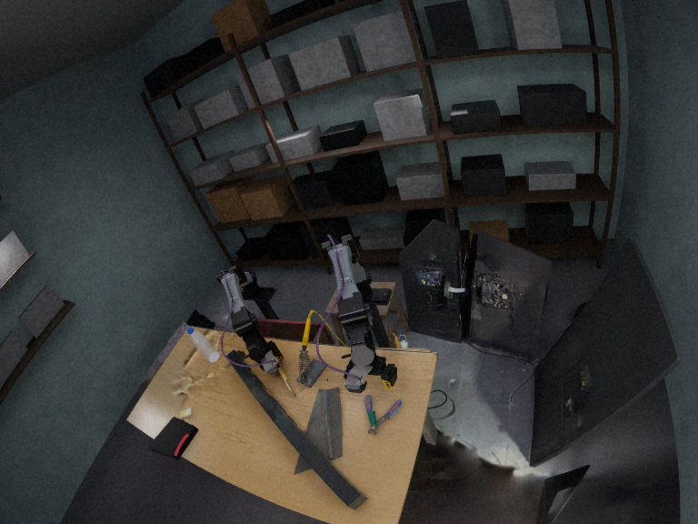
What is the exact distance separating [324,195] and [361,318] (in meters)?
1.899

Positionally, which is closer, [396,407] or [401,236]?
[396,407]

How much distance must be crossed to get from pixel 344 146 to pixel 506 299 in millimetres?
1472

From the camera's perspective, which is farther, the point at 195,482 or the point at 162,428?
the point at 195,482

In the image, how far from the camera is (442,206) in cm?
214.8

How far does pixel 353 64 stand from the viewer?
73.85 inches

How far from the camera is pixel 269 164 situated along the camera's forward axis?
249.8 centimetres

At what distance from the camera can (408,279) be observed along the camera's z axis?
192.8cm

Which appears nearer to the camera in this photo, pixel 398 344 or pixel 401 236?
pixel 398 344

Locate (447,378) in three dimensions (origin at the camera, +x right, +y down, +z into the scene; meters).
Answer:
(0.592, 0.701, 1.800)

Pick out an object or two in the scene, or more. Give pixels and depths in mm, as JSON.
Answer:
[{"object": "black angular panel", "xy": [435, 311], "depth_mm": 1958}, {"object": "long dark grey beam", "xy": [330, 471], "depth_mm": 756}, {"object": "soldering iron stand", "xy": [316, 365], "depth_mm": 1151}, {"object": "grey metal plate", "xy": [325, 434], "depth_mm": 921}, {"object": "dark grey panel", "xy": [516, 310], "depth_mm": 1681}, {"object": "clear plastic bottle", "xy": [212, 352], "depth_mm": 1294}]

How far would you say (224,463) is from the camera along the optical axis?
0.910 metres

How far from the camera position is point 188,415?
1.097 metres

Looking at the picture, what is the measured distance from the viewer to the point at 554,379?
4.362 ft

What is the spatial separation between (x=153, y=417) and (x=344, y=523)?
0.972m

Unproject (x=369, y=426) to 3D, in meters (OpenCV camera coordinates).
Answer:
(0.063, 0.504, 0.908)

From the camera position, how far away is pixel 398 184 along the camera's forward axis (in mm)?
2268

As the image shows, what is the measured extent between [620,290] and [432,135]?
143.4 centimetres
